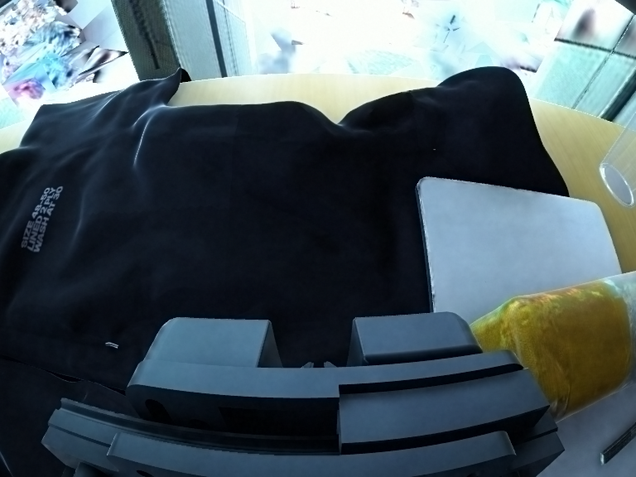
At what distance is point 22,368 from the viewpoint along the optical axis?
5.69 inches

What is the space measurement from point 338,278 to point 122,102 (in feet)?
0.886

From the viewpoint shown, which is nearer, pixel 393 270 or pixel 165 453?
pixel 165 453

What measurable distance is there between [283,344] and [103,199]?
0.519ft

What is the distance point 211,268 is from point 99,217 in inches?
3.72

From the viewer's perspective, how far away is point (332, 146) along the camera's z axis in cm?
18.9

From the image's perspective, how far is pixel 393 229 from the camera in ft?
0.669

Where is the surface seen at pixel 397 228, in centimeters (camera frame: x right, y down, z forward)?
(5.2, -0.7, 20.3)

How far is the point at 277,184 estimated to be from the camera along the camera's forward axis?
183mm

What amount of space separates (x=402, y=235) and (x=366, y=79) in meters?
0.188

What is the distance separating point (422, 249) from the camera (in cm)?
19.0

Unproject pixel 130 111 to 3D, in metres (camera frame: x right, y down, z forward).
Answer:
(-0.176, -0.119, 0.243)

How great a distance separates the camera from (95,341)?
15.7cm

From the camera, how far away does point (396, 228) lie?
20.3 cm

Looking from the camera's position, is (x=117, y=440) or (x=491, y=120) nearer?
(x=117, y=440)

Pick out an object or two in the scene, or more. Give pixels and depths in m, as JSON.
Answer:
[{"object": "small dark bar", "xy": [604, 451], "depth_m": 0.115}]

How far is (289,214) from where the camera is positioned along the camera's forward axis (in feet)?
0.619

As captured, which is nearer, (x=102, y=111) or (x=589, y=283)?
(x=589, y=283)
